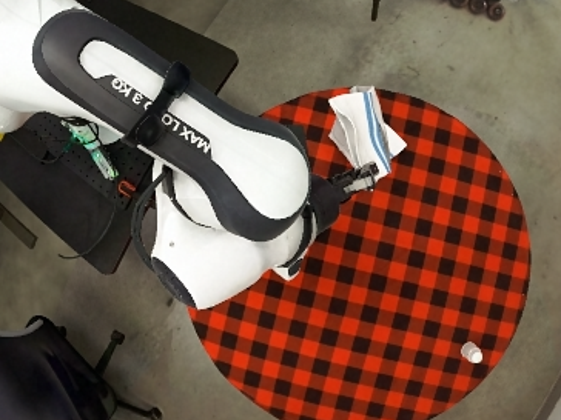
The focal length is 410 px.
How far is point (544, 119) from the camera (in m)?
1.807
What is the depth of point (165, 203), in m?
0.362
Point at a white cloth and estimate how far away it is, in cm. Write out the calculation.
Position in the image: (350, 137)
Endpoints: (342, 95), (386, 175)
Apparent size = √((386 − 342)² + (175 − 95)²) = 91 px
Physical size ≈ 14.0 cm
Depth = focal length × physical size / apparent size = 410 × 14.0 / 91 = 63.1 cm
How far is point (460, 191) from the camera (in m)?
1.011
